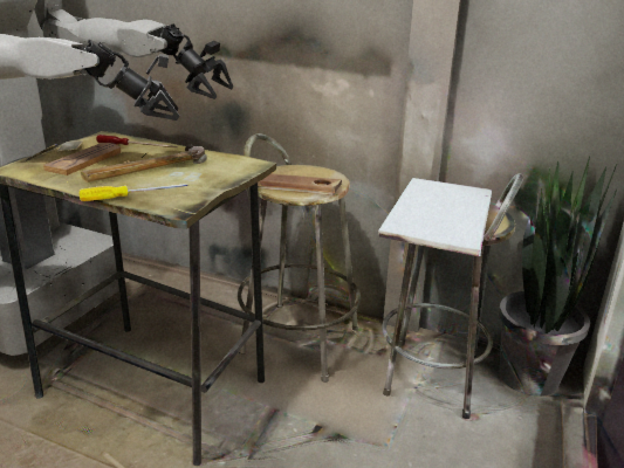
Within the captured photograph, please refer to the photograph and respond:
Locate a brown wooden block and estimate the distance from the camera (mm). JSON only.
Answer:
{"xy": [72, 160], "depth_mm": 1503}

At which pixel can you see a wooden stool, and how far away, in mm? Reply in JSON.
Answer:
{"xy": [294, 170], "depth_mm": 1938}

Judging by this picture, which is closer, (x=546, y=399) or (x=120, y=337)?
(x=546, y=399)

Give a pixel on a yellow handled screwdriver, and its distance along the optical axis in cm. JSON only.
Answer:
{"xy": [104, 192], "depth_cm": 131.4}

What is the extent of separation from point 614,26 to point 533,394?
109.0 cm

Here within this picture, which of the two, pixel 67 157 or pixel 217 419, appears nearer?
pixel 67 157

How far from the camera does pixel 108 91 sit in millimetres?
2281

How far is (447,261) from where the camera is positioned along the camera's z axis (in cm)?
203.4

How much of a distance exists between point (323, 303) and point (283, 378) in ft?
0.930

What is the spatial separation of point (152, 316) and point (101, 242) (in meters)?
0.318

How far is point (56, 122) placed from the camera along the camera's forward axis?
2.432 m

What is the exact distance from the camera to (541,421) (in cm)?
176.6

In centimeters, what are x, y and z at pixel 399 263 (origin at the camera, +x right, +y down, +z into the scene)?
(30.3, 10.3, 206.7)

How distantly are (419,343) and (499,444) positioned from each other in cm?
48.4

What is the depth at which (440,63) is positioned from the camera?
5.750ft

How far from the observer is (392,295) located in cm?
212.9

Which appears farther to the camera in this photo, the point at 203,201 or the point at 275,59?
the point at 275,59

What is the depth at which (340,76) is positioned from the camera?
75.61 inches

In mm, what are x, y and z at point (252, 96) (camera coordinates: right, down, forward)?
(-206, -474, 2065)

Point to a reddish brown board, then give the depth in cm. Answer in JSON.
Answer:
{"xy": [323, 183], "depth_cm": 181.3}

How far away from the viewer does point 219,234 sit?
2.354 m
